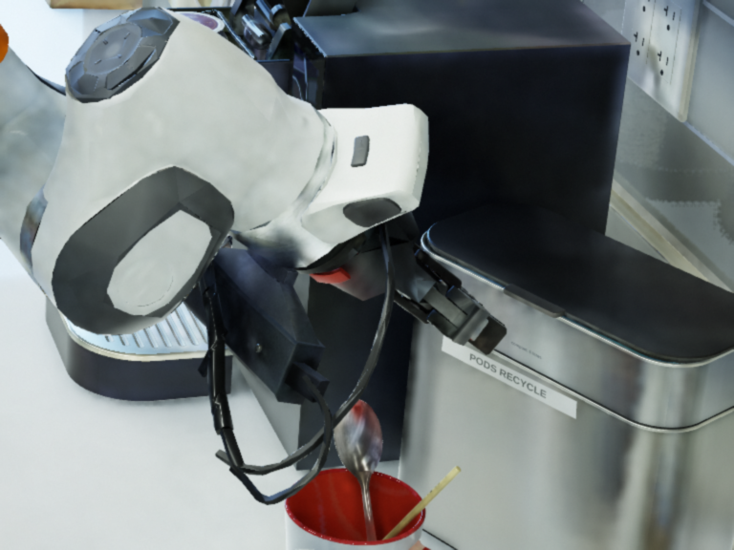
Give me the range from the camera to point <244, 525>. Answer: 1.6 metres
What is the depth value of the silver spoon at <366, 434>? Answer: 1.4 metres
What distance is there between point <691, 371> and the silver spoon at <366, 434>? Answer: 0.2 metres
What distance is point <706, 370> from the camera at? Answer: 1.4 metres
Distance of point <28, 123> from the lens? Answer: 1.3 metres
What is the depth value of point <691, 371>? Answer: 1.4 metres
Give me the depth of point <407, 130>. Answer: 1.2 metres
